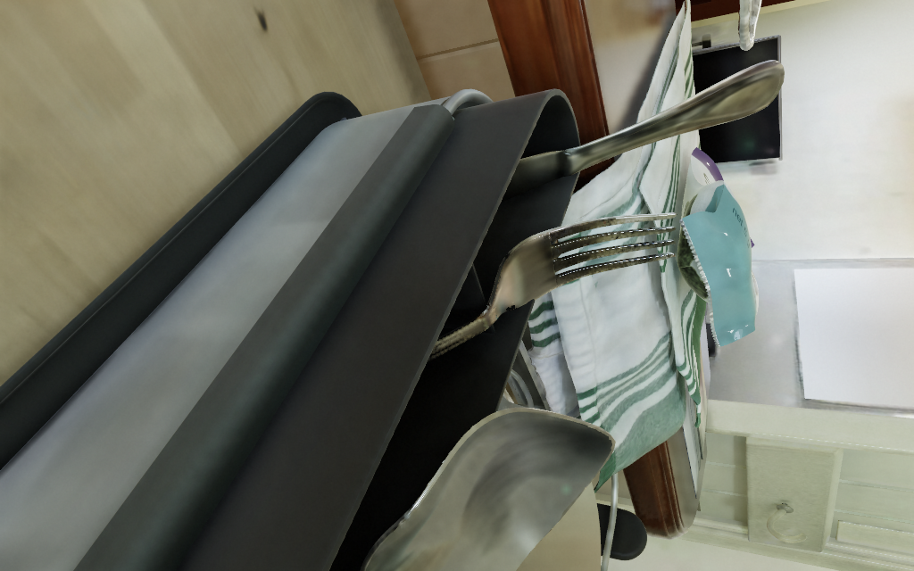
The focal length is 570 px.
Estimate the actual length of the snack packet.
Options: 2.6 cm | 5.6 cm | 25.1 cm | 11.8 cm
Answer: 11.8 cm
What depth does the camera see the dishrack drip tray located at x=208, y=224 at?
Options: 20.1 cm | 13.3 cm | 8.9 cm
Answer: 20.1 cm
For the snack packet, is its width over 3 cm?
Options: Yes | No
Answer: Yes
What's the camera's distance to the snack packet?
Options: 16.2 cm | 32.4 cm
Answer: 32.4 cm
depth from camera for the silver fork
Options: 19.3 cm | 29.9 cm
Answer: 19.3 cm
